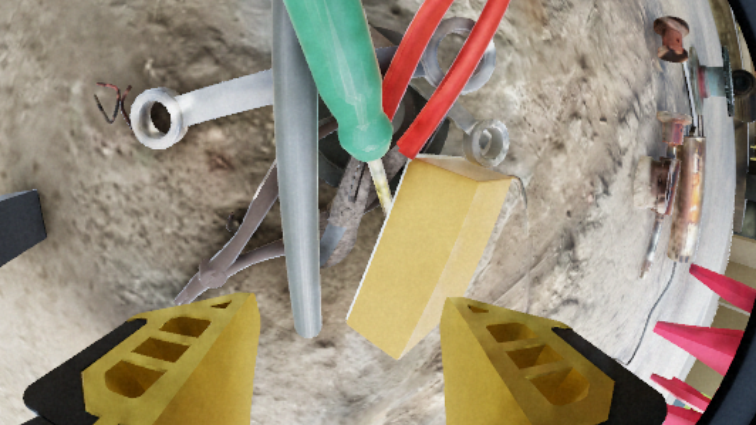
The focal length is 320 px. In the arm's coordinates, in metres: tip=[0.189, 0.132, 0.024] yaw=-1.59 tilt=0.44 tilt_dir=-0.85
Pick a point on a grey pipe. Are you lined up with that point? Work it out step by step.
Grey pipe: at (301, 221)
Going straight down, the gripper lands at: (295, 220)
Offset right in the picture: about 0.004 m
Offset up in the picture: about -0.001 m
Picture right, in the arm's axes = (cos(yaw), sin(yaw)) = (cos(-1.59), sin(-1.59)) = (-0.019, -1.000)
Picture up, in the arm's axes = (-sin(yaw), cos(yaw)) = (1.000, -0.019)
Move = offset right * picture right + offset up * picture up = 0.004 * (-0.019, -1.000) + (-0.001) * (1.000, -0.019) = (-0.001, -0.004) m
Target = tip + move = (0.189, 0.132) + (-0.001, -0.004) = (0.188, 0.128) m
Distance to move = sqrt((-0.001)^2 + (-0.004)^2) = 0.004 m
Lined up (within 0.02 m)? 0.004 < 0.02, so yes
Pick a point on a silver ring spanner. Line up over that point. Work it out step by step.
Silver ring spanner: at (142, 127)
Going straight down, the gripper lands at: (295, 220)
Offset right in the picture: about -0.106 m
Offset up in the picture: about 0.058 m
Picture right, in the arm's axes = (cos(yaw), sin(yaw)) = (cos(-1.59), sin(-1.59)) = (-0.019, -1.000)
Picture up, in the arm's axes = (-sin(yaw), cos(yaw)) = (1.000, -0.019)
Move = offset right * picture right + offset up * picture up = -0.106 * (-0.019, -1.000) + 0.058 * (1.000, -0.019) = (0.060, 0.105) m
Target = tip + move = (0.189, 0.132) + (0.060, 0.105) = (0.249, 0.237) m
Distance to move = sqrt(0.060^2 + 0.105^2) = 0.121 m
Lined up before moving (within 0.02 m)? 0.121 >= 0.02, so no
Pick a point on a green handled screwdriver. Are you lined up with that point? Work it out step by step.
Green handled screwdriver: at (331, 0)
Going straight down, the gripper lands at: (295, 220)
Offset right in the picture: about 0.002 m
Offset up in the picture: about 0.103 m
Picture right, in the arm's axes = (cos(yaw), sin(yaw)) = (cos(-1.59), sin(-1.59)) = (-0.019, -1.000)
Picture up, in the arm's axes = (-sin(yaw), cos(yaw)) = (1.000, -0.019)
Move = offset right * picture right + offset up * picture up = 0.002 * (-0.019, -1.000) + 0.103 * (1.000, -0.019) = (0.103, -0.004) m
Target = tip + move = (0.189, 0.132) + (0.103, -0.004) = (0.292, 0.128) m
Distance to move = sqrt(0.103^2 + (-0.004)^2) = 0.103 m
Lined up (within 0.02 m)? 0.103 >= 0.02, so no
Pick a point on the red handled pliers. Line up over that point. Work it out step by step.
Red handled pliers: at (481, 41)
Going straight down, the gripper lands at: (295, 220)
Offset right in the picture: about 0.102 m
Offset up in the picture: about 0.111 m
Picture right, in the arm's axes = (cos(yaw), sin(yaw)) = (cos(-1.59), sin(-1.59)) = (-0.019, -1.000)
Picture up, in the arm's axes = (-sin(yaw), cos(yaw)) = (1.000, -0.019)
Move = offset right * picture right + offset up * picture up = 0.102 * (-0.019, -1.000) + 0.111 * (1.000, -0.019) = (0.109, -0.104) m
Target = tip + move = (0.189, 0.132) + (0.109, -0.104) = (0.298, 0.028) m
Distance to move = sqrt(0.109^2 + (-0.104)^2) = 0.151 m
Lined up before moving (within 0.02 m)? 0.151 >= 0.02, so no
